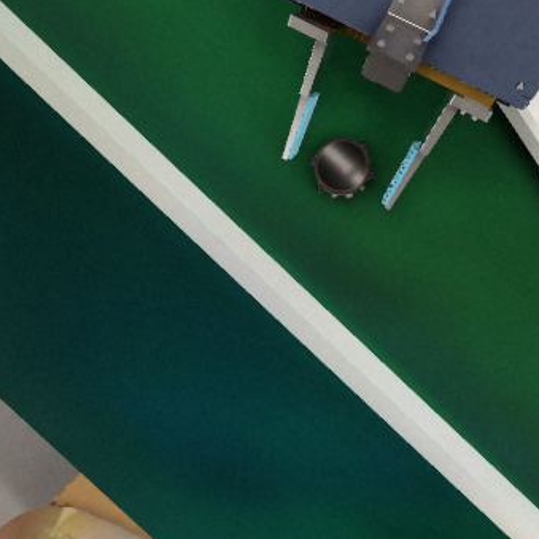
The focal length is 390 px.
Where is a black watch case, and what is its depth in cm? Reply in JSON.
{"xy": [347, 170], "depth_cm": 30.4}
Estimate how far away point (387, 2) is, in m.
0.210
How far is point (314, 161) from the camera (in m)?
0.310
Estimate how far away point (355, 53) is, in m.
0.312
